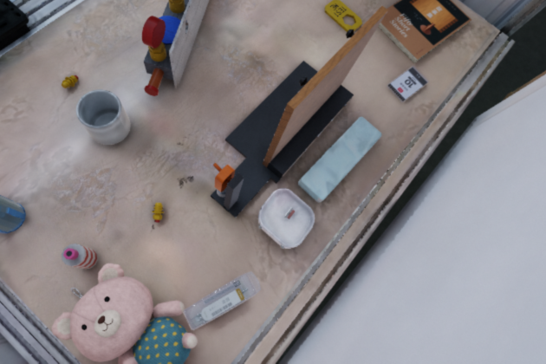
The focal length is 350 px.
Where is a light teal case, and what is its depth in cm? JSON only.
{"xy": [354, 139], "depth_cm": 68.8}
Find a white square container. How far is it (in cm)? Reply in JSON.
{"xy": [276, 214], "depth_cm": 61.4}
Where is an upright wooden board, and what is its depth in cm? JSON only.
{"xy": [289, 110], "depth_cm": 46.4}
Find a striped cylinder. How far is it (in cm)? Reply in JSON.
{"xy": [83, 255], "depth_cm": 52.6}
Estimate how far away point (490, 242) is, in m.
0.387
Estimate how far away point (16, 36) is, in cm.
69.9
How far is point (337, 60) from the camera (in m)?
0.485
